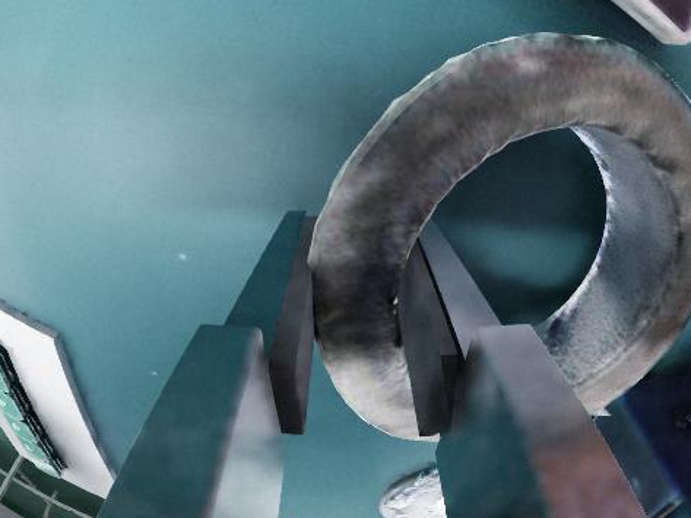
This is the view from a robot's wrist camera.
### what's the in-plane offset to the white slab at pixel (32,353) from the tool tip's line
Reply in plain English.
Depth aside, aligning with the white slab at pixel (32,353) needs a move of 16.2 cm left and 7.3 cm down.

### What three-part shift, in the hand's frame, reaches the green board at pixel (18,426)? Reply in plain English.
The gripper-frame move from the fingertips to the green board at pixel (18,426) is 21.7 cm left, 13.6 cm down and 0.7 cm forward.

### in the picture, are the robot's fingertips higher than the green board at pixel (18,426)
Yes.

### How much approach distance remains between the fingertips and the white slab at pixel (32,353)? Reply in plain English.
Depth-wise, along the approach, the white slab at pixel (32,353) lies in front of the fingers by 2.2 cm.

